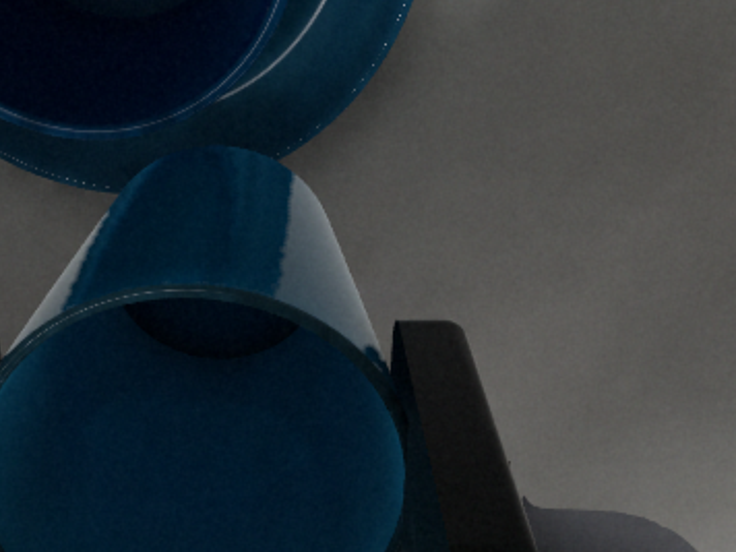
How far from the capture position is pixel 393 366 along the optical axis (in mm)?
107

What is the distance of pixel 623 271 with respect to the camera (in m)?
0.219

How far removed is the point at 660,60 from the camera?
20.2 centimetres

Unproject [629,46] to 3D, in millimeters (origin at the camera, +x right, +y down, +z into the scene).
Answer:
(46, -40, 200)

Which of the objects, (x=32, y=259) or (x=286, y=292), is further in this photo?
(x=32, y=259)

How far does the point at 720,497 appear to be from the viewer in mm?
243

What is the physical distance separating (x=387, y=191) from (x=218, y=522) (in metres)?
0.100

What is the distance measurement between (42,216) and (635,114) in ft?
0.369

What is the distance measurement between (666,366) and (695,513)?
0.039 m

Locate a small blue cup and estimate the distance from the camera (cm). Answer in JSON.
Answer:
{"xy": [170, 528], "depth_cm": 11.9}

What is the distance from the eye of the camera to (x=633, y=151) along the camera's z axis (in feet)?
0.684

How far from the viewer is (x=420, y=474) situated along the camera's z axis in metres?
0.088

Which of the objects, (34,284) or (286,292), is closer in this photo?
(286,292)

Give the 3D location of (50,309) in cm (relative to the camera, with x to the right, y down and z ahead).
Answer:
(-2.8, 0.3, 9.3)

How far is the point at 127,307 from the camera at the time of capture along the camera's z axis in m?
0.144

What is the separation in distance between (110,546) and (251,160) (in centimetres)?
4.9

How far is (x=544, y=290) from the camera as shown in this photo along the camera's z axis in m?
0.219

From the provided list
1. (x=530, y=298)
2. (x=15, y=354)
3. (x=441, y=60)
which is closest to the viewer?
(x=15, y=354)
